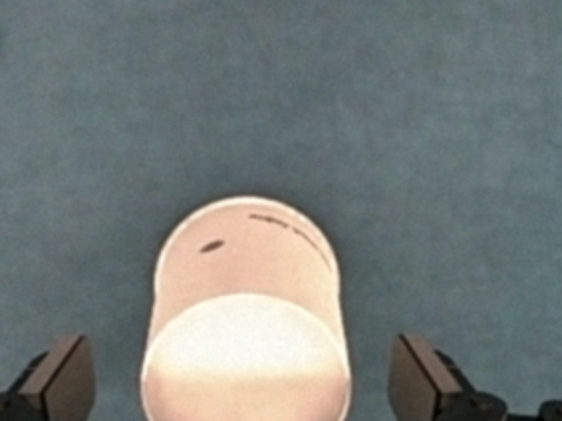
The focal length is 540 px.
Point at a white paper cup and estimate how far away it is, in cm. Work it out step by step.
Pixel: (231, 362)
Opposite edges: (147, 344), (341, 322)
Span in the image = sqrt((341 - 147)^2 + (344 - 322)^2) = 195 px
Physical span ≈ 5.1 cm
Distance = focal length * physical span / span in the image = 540 * 5.1 / 195 = 14.1 cm
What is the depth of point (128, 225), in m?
0.21
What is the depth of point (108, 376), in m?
0.23
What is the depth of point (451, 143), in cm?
19.6
